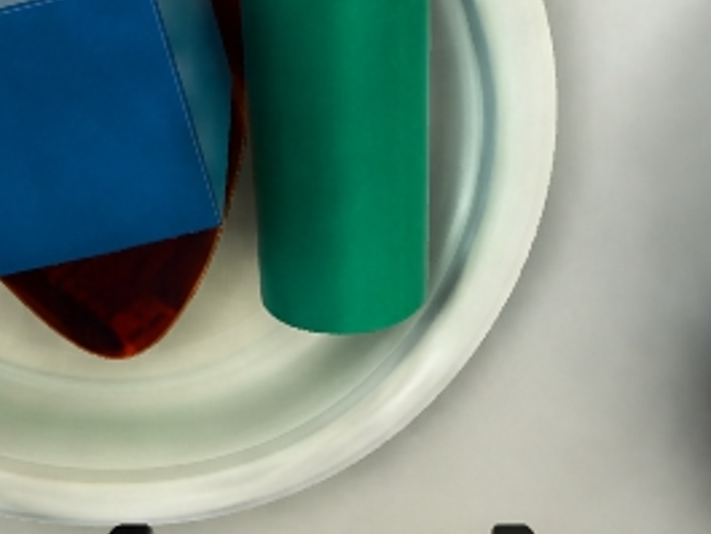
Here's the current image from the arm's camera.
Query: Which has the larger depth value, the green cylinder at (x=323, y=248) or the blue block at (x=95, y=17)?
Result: That's the green cylinder.
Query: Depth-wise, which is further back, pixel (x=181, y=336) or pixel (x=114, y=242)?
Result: Pixel (x=181, y=336) sits farther back.
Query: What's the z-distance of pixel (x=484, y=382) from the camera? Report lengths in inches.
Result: 9.1 in, roughly.
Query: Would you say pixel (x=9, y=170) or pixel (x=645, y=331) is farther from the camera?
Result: My answer is pixel (x=645, y=331).
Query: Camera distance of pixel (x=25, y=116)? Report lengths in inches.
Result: Roughly 4.9 in.
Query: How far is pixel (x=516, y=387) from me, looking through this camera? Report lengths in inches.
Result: 9.2 in.
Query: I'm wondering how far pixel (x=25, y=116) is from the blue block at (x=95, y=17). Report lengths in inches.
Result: That's roughly 0.5 in.
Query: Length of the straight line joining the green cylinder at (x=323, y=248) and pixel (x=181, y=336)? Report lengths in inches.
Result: 2.0 in or so.
